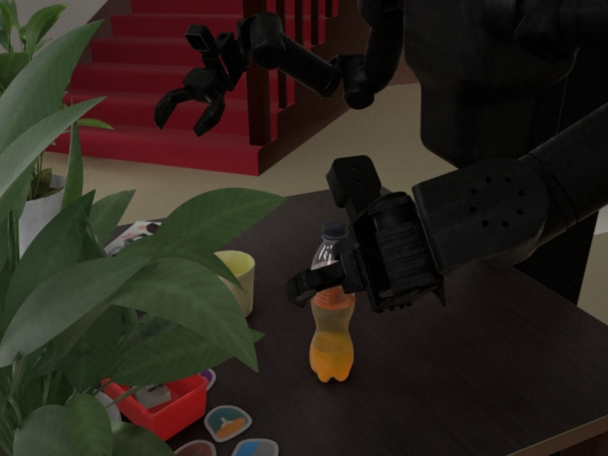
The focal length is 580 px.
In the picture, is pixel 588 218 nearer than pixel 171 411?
No

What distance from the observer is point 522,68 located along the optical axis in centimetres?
93.8

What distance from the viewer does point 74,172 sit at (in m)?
0.509

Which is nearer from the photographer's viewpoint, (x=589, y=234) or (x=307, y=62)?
(x=589, y=234)

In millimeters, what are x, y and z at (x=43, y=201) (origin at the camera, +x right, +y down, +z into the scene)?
(-490, -50, 1078)

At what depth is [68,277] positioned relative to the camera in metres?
0.377

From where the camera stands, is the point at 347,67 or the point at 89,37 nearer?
the point at 89,37

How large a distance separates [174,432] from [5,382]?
0.315 m

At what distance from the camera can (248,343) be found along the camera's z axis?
1.020 ft

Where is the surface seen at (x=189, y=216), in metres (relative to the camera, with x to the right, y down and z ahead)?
(-0.100, -0.010, 0.502)

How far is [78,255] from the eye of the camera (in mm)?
442

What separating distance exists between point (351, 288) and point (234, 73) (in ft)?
2.866

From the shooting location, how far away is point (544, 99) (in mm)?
1020

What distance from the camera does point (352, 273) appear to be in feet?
2.071

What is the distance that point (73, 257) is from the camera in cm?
44.3

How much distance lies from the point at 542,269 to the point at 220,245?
3.049ft

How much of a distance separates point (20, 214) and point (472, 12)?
2.338 feet

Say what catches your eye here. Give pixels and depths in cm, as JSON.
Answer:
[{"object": "potted plant", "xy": [74, 272], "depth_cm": 37.6}]
